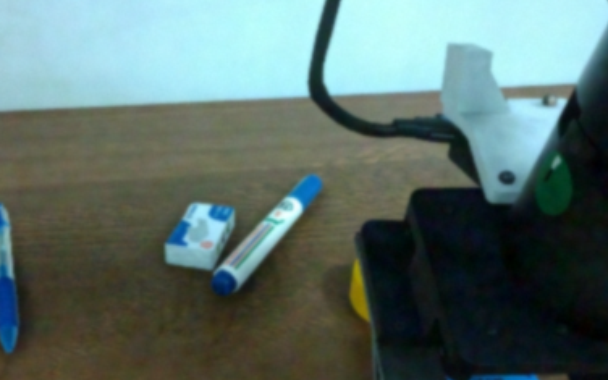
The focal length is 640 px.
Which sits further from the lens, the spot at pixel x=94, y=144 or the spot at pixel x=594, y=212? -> The spot at pixel x=94, y=144
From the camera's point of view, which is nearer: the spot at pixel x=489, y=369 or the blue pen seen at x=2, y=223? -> The spot at pixel x=489, y=369
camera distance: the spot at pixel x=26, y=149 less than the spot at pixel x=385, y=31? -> Yep
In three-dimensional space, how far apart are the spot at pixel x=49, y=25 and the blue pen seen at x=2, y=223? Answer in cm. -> Approx. 22.6 centimeters
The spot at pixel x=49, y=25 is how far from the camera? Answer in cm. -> Approx. 54.2 centimeters
